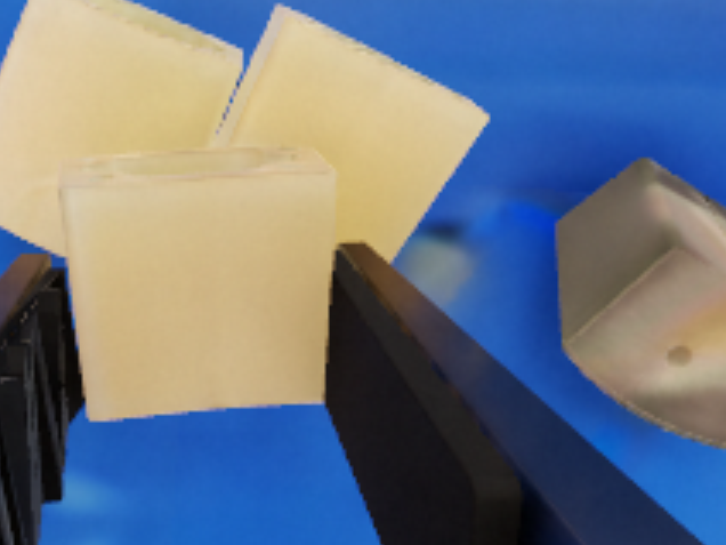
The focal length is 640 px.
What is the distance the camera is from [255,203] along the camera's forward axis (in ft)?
0.228

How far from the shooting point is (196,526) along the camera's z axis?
0.420 ft

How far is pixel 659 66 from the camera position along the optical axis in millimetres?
180

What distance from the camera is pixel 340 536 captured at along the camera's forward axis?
136 mm

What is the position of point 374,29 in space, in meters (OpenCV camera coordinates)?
(-0.002, -0.062, 0.159)

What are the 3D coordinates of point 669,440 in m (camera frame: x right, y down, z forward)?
(0.059, 0.034, 0.161)

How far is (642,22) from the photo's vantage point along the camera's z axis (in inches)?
6.89

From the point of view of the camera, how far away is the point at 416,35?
0.531 ft

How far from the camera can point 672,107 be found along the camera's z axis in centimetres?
18.0

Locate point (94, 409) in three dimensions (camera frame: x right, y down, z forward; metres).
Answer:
(-0.035, 0.017, 0.075)

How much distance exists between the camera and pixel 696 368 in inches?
5.52

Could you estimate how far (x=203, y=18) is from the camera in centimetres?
14.3
